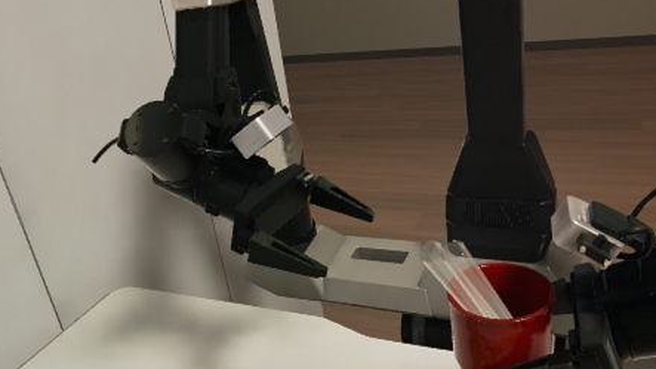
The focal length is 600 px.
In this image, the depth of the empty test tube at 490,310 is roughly 17.5 in.
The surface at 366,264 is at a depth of 37.6 in.
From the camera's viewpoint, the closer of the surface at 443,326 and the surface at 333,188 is the surface at 333,188.
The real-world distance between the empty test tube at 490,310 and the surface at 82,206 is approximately 26.1 in.
